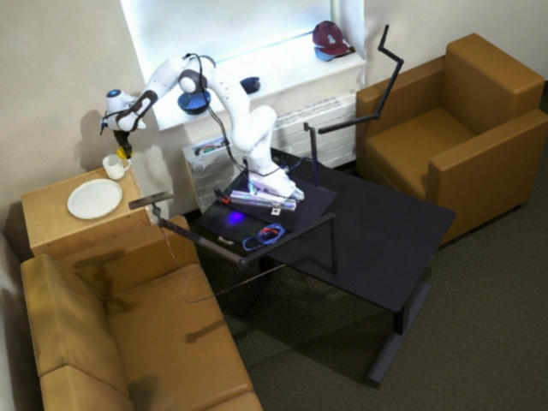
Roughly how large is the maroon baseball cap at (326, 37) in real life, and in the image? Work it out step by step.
True span ≈ 20.1 cm
Edges: (319, 23), (335, 55)
Span in the image = √((335 - 319)² + (55 - 23)²) = 36 px
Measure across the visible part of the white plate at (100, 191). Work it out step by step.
True span ≈ 26.2 cm
Edges: (70, 211), (119, 186)
Span in the image = √((119 - 70)² + (211 - 186)²) = 55 px
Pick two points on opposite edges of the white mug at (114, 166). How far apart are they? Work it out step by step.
True span ≈ 11.4 cm
Edges: (102, 162), (124, 170)
Span in the image = √((124 - 102)² + (170 - 162)²) = 23 px
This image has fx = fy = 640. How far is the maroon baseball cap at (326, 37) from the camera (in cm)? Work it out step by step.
Depth = focal length · true span / span in the image = 640 · 20.1 / 36 = 357.3 cm
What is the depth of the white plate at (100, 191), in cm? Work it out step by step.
Depth = focal length · true span / span in the image = 640 · 26.2 / 55 = 304.9 cm
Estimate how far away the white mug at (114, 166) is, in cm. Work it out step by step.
Depth = focal length · true span / span in the image = 640 · 11.4 / 23 = 317.2 cm
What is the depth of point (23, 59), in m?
2.84
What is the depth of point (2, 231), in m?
3.40
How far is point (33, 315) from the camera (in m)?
2.49
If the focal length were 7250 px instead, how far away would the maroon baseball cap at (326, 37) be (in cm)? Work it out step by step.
Depth = focal length · true span / span in the image = 7250 · 20.1 / 36 = 4047.9 cm
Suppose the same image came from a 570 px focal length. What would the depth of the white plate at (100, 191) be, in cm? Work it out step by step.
Depth = focal length · true span / span in the image = 570 · 26.2 / 55 = 271.5 cm
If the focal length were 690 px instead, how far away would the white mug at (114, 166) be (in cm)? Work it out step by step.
Depth = focal length · true span / span in the image = 690 · 11.4 / 23 = 342.0 cm
